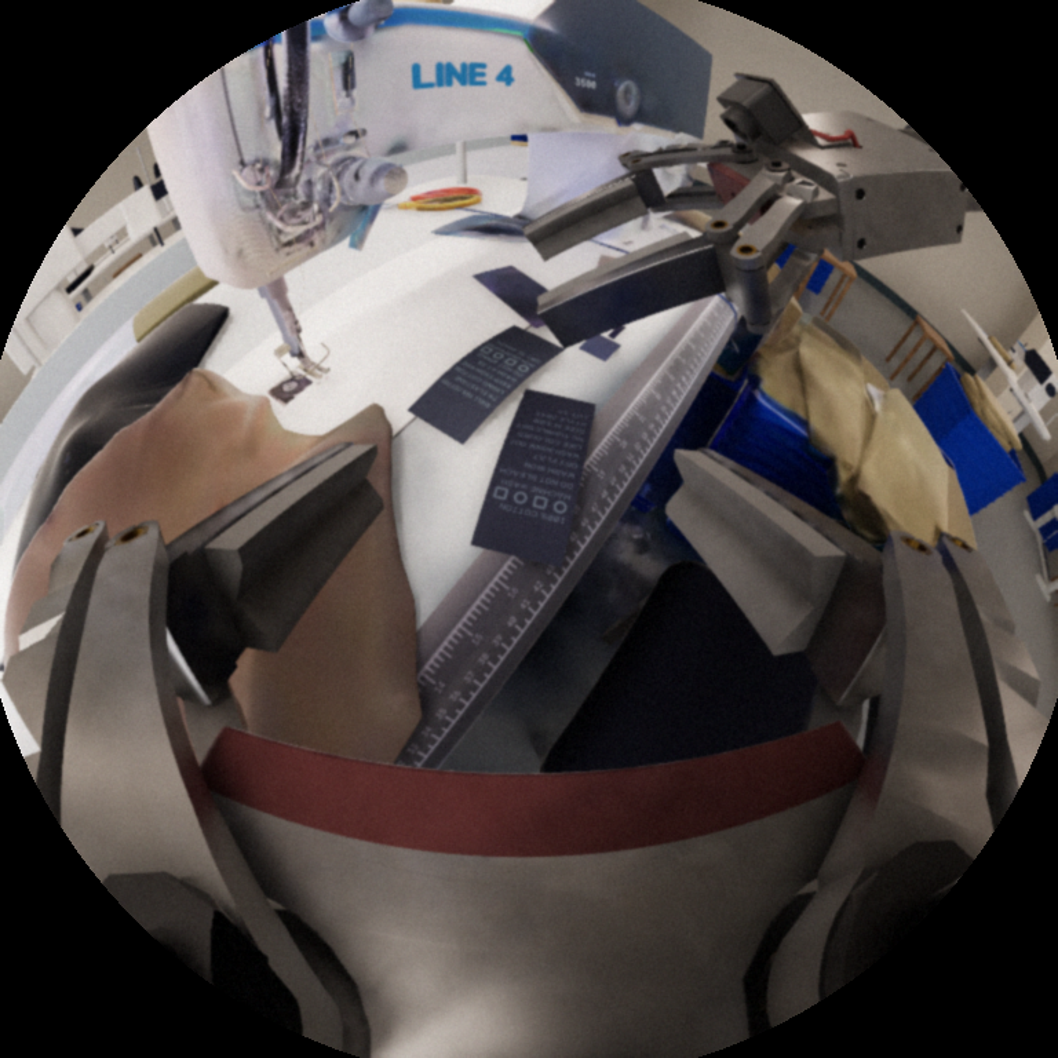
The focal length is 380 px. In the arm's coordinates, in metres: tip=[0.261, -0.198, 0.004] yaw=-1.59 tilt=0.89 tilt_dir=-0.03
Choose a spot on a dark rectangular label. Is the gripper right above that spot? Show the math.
Dark rectangular label: pixel (535, 467)
Going straight down, the gripper lands at: (520, 532)
Error right in the image ≈ 0.006 m
Error up in the image ≈ 0.032 m
Image right, in the arm's axes = (cos(yaw), sin(yaw)) = (cos(-1.59), sin(-1.59)) = (-0.019, -1.000)
Image up, in the arm's axes = (-sin(yaw), cos(yaw)) = (1.000, -0.019)
Move = error right * image right + error up * image up = 0.006 * (-0.019, -1.000) + 0.032 * (1.000, -0.019) = (0.032, -0.007) m
Goal = tip + move = (0.261, -0.198) + (0.032, -0.007) = (0.293, -0.205) m
Length of the move = sqrt(0.032^2 + (-0.007)^2) = 0.033 m
Lined up (within 0.02 m)? 0.033 >= 0.02, so no
